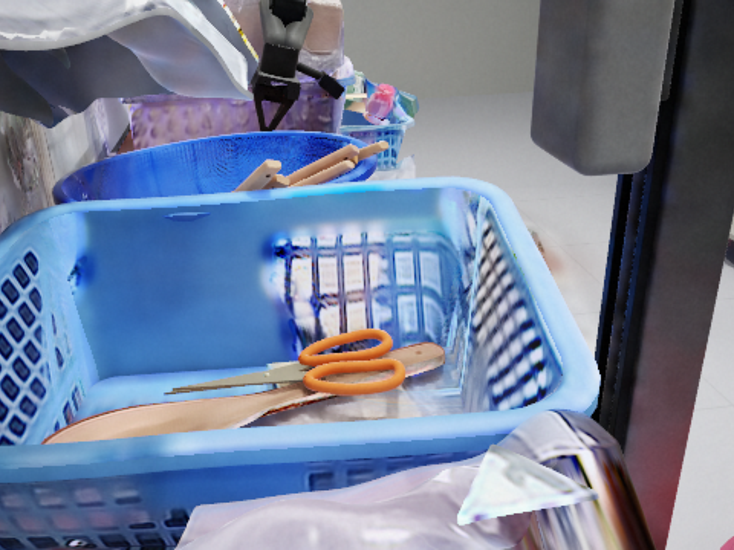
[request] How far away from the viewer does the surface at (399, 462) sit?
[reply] In camera coordinates, the surface at (399, 462) has a depth of 39.5 cm.
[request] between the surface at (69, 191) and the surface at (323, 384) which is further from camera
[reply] Depth comparison of the surface at (69, 191) and the surface at (323, 384): the farther is the surface at (69, 191).
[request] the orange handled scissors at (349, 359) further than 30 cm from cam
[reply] Yes
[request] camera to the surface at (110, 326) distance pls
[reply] From where the picture was taken, the surface at (110, 326) is about 64.4 cm away.
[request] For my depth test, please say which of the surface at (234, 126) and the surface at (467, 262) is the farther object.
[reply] Of the surface at (234, 126) and the surface at (467, 262), the camera is farther from the surface at (234, 126).
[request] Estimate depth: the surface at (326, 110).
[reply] Measured from the camera, the surface at (326, 110) is 127.0 cm away.
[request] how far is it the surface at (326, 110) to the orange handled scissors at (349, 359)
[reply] A straight line from the surface at (326, 110) to the orange handled scissors at (349, 359) would be 77.3 cm long.
